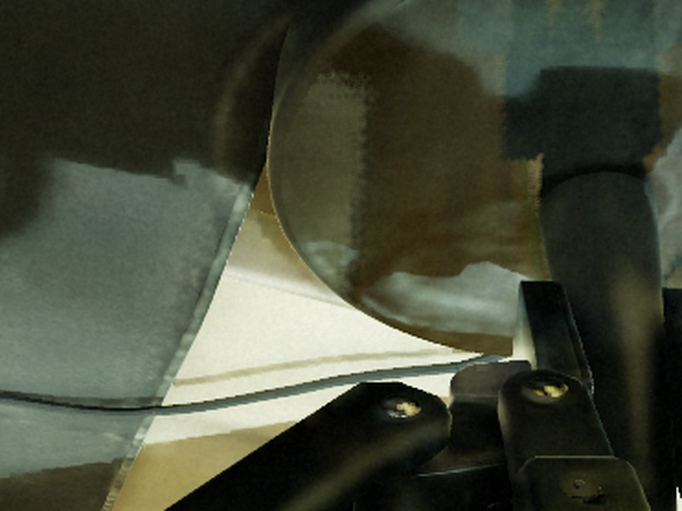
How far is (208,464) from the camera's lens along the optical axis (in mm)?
323

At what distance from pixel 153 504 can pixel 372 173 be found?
0.23m

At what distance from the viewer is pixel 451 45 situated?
149 mm

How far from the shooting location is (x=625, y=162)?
6.52 inches

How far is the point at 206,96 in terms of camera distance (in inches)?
7.65

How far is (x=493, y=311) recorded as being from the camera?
20.6cm

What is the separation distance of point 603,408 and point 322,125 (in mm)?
64

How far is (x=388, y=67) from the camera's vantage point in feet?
0.50

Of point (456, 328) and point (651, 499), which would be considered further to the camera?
point (456, 328)

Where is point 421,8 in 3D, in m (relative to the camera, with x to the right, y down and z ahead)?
(0.012, -0.036, 0.144)

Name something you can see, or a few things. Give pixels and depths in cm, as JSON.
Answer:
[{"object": "cord", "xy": [147, 410], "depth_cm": 27.1}]

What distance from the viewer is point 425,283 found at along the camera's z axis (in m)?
0.20

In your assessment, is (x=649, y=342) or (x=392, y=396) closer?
(x=392, y=396)

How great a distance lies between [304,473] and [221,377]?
166 millimetres

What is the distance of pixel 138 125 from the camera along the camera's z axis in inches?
7.85

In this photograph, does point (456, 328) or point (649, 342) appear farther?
point (456, 328)

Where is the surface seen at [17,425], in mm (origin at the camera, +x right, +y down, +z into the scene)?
(-95, 50, 302)

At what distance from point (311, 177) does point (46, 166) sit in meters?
0.06
